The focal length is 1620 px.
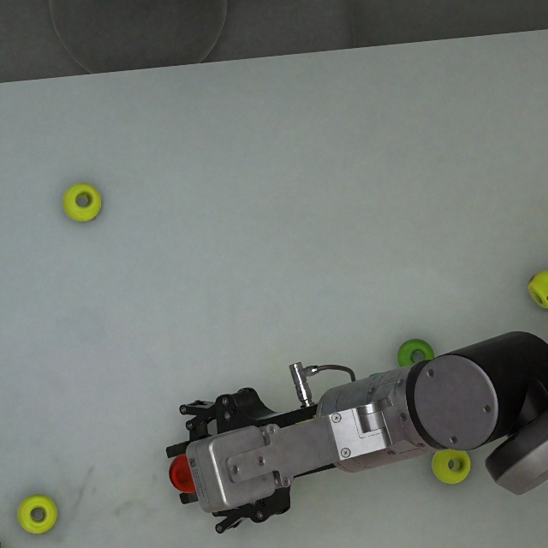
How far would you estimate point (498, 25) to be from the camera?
2023 mm

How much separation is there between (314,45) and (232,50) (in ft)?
0.287

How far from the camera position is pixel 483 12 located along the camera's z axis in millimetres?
2022

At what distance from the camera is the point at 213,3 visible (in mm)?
1582

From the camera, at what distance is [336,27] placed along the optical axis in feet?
5.638

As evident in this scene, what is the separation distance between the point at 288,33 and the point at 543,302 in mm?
597

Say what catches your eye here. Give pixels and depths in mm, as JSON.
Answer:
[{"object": "yellow bead", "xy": [459, 459], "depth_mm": 1197}]

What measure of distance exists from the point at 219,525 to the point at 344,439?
182 millimetres

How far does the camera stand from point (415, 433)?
986 mm

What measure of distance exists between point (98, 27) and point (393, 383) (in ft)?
2.242

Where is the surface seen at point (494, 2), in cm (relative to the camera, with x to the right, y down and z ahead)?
(27.6, -34.0, 202.5)

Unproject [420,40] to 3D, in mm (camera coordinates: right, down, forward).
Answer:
(182, -289, 2009)

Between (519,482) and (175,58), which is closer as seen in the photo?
(519,482)

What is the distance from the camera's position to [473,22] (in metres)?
2.019

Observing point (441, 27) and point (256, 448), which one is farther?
point (441, 27)

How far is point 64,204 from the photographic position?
1.180 metres

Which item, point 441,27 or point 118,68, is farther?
point 441,27

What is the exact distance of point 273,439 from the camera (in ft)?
3.084
